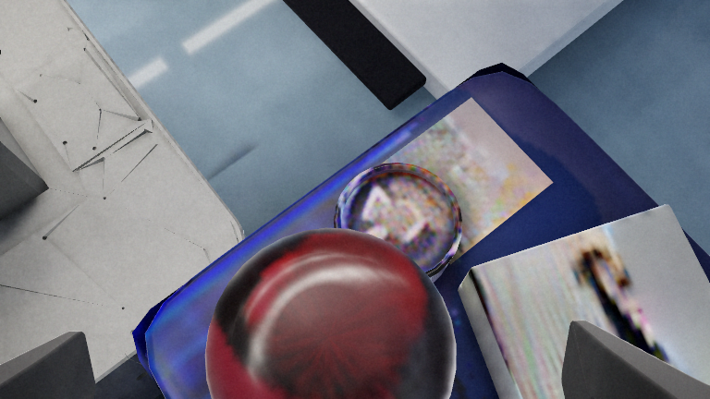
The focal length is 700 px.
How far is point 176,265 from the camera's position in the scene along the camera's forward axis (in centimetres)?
65.2

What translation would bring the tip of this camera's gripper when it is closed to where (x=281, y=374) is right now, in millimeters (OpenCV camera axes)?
(-13, 15, 45)

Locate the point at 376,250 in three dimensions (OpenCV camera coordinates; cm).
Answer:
(0.6, 1.4, 18.9)

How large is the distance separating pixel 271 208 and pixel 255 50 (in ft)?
0.82

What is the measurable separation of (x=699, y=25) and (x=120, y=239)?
885 millimetres

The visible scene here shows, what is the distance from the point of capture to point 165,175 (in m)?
0.69

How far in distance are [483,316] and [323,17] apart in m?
0.74

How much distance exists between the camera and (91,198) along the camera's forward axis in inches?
26.62

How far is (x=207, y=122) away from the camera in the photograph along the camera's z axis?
990mm

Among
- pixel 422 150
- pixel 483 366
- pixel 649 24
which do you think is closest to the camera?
pixel 483 366

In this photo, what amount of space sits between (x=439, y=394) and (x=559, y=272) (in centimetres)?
18.0

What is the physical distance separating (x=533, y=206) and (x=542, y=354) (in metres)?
0.10

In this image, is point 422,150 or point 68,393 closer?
point 68,393

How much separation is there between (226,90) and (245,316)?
0.86 meters

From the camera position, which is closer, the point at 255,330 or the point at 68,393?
the point at 68,393

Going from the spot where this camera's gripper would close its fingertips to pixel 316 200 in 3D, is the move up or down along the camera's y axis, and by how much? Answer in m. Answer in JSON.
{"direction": "up", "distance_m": 0.028}

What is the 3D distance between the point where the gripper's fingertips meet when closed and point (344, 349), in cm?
4.7

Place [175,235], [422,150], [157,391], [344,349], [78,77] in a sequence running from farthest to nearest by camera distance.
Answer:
[157,391], [78,77], [175,235], [422,150], [344,349]

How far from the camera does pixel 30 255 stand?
2.150 ft

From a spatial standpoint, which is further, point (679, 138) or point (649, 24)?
point (649, 24)

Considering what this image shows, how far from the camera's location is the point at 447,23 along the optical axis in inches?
38.44

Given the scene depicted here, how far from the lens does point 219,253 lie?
25.87 inches

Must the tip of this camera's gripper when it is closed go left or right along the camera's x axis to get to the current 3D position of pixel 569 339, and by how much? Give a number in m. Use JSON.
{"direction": "right", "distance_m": 0.044}

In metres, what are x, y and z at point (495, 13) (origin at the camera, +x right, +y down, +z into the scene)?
(0.197, -0.262, 0.982)

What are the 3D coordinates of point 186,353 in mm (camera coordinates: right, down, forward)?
(-91, 83, 376)

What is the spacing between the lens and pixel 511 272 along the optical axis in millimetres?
343

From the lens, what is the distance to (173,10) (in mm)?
1055
